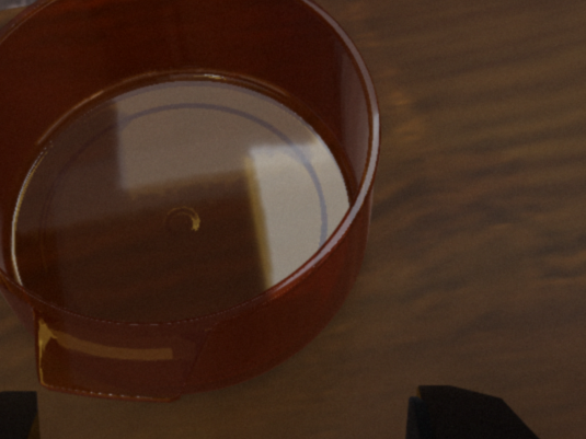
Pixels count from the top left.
How far away does pixel x=12, y=327 sit from the point where this was shot (cm)?
27 cm.

Checking: how far is the reddish-brown pot @ x=219, y=193 from my camera right now (cm)?
28 cm.

Tell me if pixel x=414, y=147 is nearer to the camera than 10 cm. (Y/N)
N.

